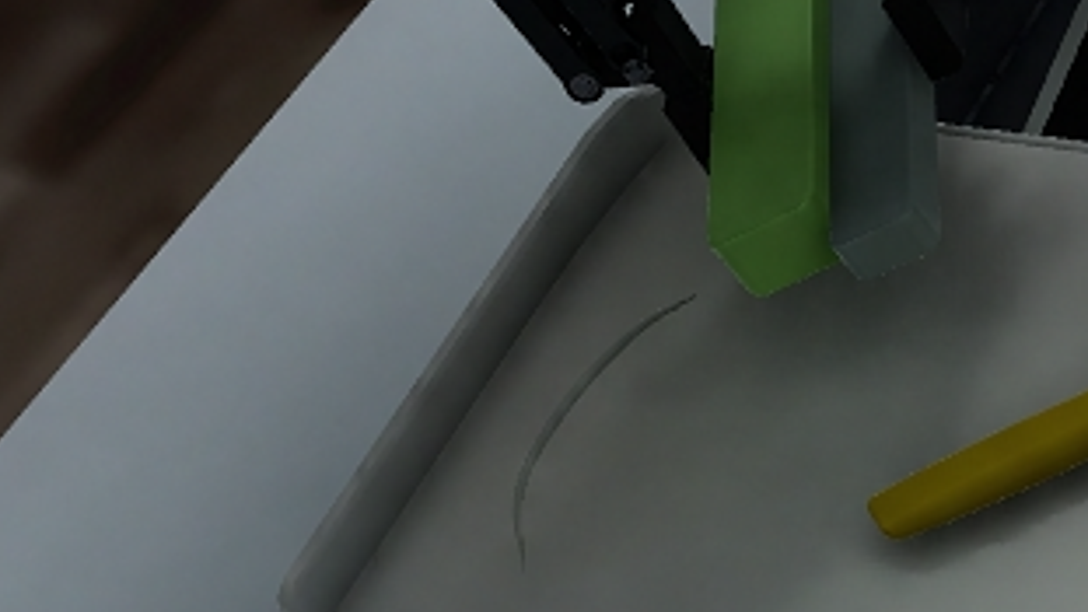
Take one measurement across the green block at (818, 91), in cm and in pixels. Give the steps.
True span ≈ 4.2 cm
Edge pixels: (713, 96), (933, 87)
Span in pixels = √((933 − 713)² + (96 − 87)²) = 220 px
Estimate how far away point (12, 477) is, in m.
0.90
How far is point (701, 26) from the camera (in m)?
0.86
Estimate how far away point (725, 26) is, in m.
0.67
